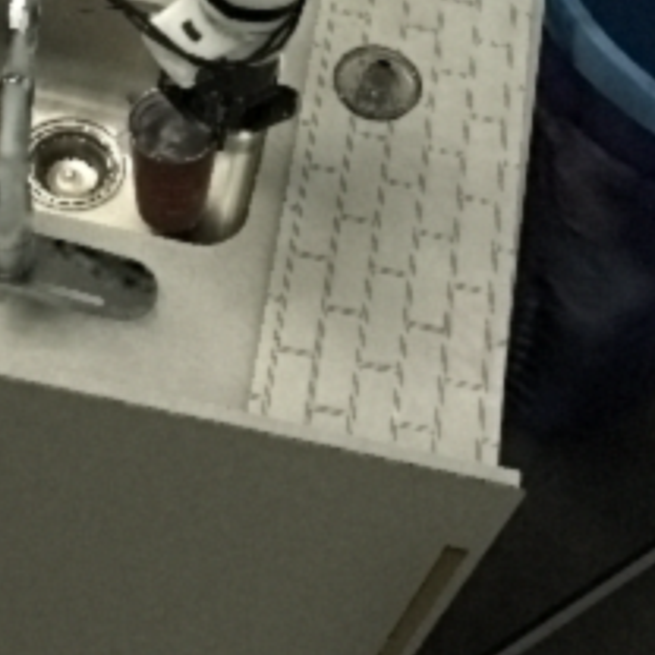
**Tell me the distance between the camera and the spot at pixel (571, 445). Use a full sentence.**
The camera sees the spot at pixel (571, 445) at a depth of 2.34 m.

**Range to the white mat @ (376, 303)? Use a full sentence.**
The white mat @ (376, 303) is at a depth of 1.36 m.

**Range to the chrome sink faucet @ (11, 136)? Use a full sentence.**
The camera depth at the chrome sink faucet @ (11, 136) is 1.23 m.

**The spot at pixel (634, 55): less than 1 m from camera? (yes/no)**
no

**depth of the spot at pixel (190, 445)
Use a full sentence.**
The range from the camera to the spot at pixel (190, 445) is 1.21 m.

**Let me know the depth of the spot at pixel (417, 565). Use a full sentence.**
The range from the camera to the spot at pixel (417, 565) is 1.35 m.

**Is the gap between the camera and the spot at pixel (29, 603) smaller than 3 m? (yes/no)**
yes

